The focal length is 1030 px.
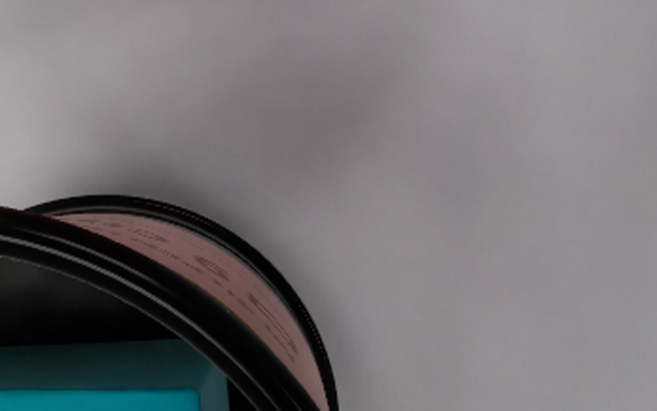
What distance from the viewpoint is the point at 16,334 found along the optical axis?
18.6 cm

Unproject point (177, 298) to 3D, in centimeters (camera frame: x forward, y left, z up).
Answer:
(9.2, 1.4, -0.8)

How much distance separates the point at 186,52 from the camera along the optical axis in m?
0.19

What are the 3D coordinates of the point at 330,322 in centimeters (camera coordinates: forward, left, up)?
(19.3, 0.0, -2.2)

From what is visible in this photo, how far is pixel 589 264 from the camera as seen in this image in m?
0.19

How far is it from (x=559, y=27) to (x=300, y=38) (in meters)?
0.05

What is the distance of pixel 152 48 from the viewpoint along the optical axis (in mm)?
189

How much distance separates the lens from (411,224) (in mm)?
193

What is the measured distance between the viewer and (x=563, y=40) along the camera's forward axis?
193mm

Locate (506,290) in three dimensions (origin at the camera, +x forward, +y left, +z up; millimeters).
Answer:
(194, -33, -16)

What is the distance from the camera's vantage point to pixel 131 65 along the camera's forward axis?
189 millimetres

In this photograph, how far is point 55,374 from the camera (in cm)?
15.8

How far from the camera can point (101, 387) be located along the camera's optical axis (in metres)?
0.15
